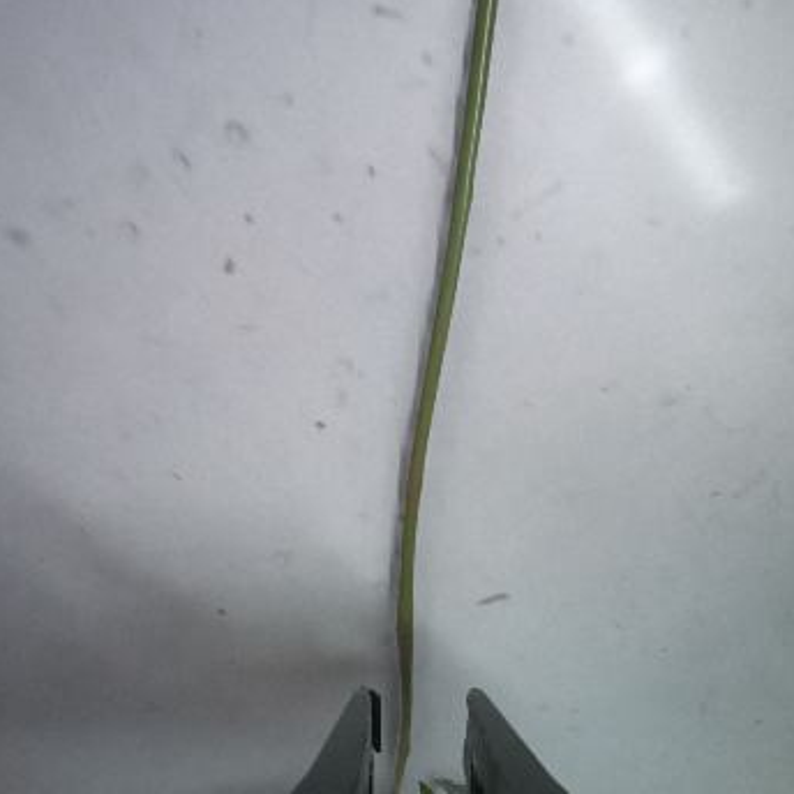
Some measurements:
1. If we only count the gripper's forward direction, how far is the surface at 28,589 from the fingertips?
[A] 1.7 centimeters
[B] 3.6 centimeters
[A] 1.7 centimeters
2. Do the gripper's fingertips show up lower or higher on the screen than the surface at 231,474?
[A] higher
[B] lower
[B] lower
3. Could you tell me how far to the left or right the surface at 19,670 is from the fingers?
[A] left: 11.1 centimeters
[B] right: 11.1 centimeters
[A] left: 11.1 centimeters
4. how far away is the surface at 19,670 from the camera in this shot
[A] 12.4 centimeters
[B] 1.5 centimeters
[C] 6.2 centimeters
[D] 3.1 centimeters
[A] 12.4 centimeters
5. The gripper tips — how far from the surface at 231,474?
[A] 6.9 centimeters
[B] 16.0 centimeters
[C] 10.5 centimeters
[A] 6.9 centimeters
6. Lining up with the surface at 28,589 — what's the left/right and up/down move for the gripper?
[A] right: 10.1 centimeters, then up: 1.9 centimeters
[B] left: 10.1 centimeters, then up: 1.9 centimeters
[B] left: 10.1 centimeters, then up: 1.9 centimeters
